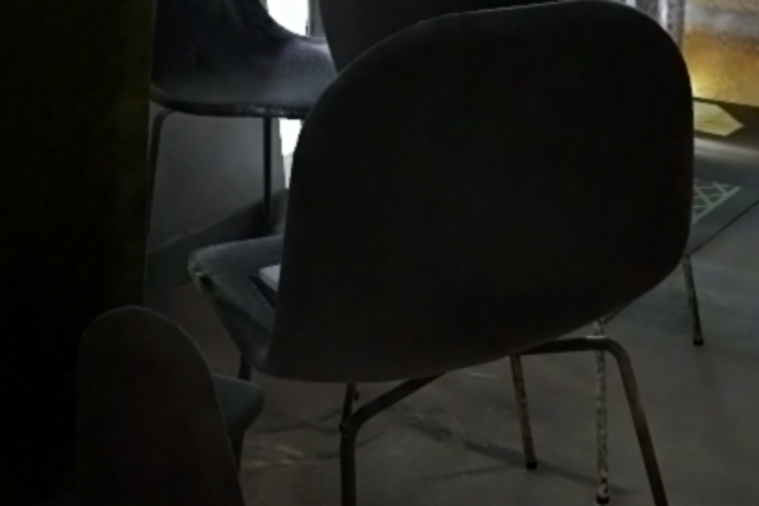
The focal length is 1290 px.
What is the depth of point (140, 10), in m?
0.917
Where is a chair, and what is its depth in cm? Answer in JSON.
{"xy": [554, 116], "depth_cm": 113.5}
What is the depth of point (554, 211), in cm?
117.9
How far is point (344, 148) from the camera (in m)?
1.072
